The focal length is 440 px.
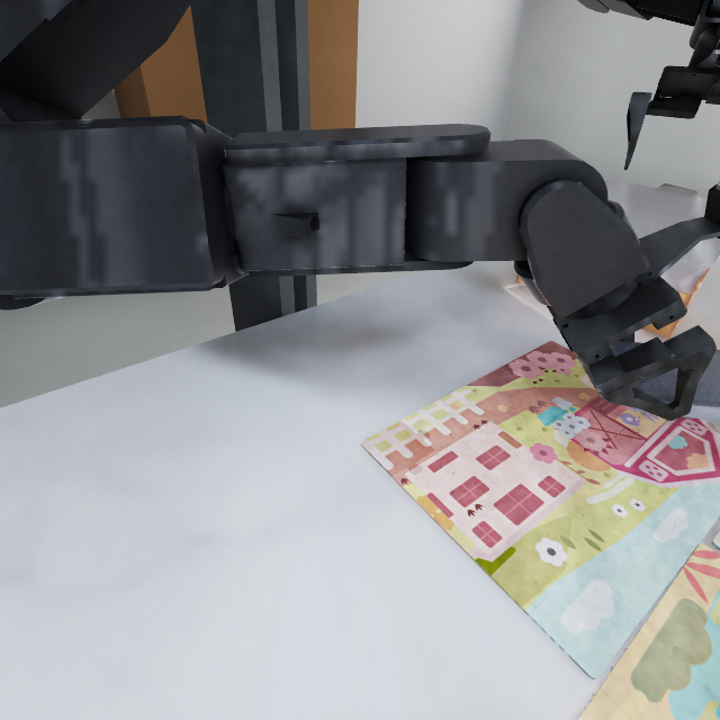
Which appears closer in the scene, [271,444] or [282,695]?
[282,695]

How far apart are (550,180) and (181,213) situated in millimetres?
194

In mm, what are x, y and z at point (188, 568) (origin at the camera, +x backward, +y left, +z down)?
(-308, 119, 145)

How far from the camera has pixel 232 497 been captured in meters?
0.356

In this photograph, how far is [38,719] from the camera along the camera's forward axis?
0.238 m

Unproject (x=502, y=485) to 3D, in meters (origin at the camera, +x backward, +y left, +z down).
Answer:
(-0.373, -0.120, 0.106)

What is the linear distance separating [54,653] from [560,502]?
14.34 inches

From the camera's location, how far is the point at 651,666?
0.267 meters

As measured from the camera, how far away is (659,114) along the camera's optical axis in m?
0.544

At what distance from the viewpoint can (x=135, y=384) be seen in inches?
18.35

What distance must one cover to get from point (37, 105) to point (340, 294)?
6.422 ft

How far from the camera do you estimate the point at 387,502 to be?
0.358 metres

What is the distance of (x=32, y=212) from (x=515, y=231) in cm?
25.7

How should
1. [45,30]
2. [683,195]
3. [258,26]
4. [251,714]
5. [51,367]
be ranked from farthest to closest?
[51,367]
[683,195]
[258,26]
[251,714]
[45,30]

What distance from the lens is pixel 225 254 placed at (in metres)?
0.252

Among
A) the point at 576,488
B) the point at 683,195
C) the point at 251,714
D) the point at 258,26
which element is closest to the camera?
the point at 251,714

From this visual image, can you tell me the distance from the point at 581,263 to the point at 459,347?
0.291m

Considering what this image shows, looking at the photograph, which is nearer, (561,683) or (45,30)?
(45,30)

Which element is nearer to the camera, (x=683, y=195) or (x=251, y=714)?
(x=251, y=714)

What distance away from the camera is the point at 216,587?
29.8 cm

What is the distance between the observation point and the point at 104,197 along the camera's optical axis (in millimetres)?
218

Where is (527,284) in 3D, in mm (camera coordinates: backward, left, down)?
(-296, -112, -51)

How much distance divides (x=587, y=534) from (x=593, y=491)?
4.7 centimetres
